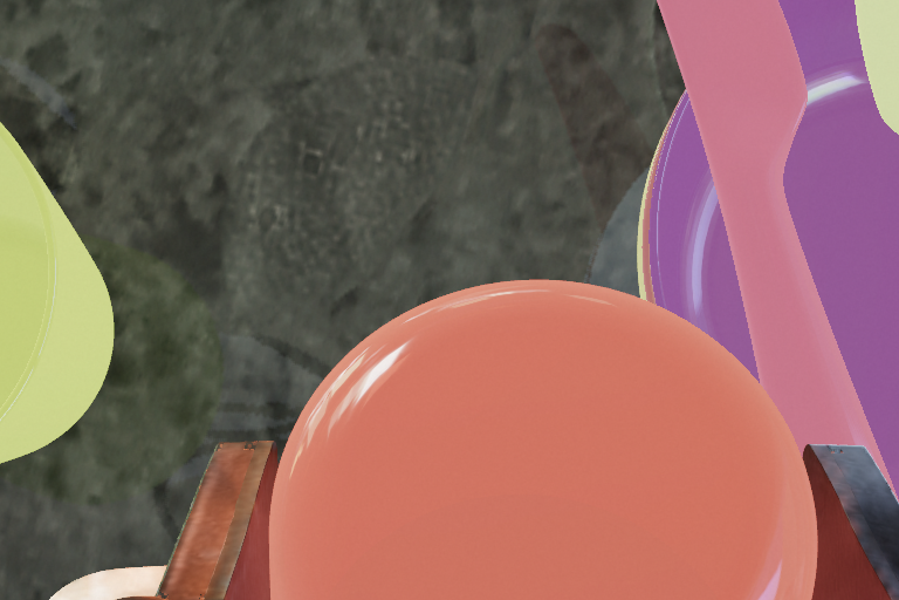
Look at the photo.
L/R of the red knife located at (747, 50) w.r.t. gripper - Right.
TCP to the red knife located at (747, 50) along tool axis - 98 mm.
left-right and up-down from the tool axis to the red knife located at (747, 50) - Right: 44 mm, up: 43 mm.
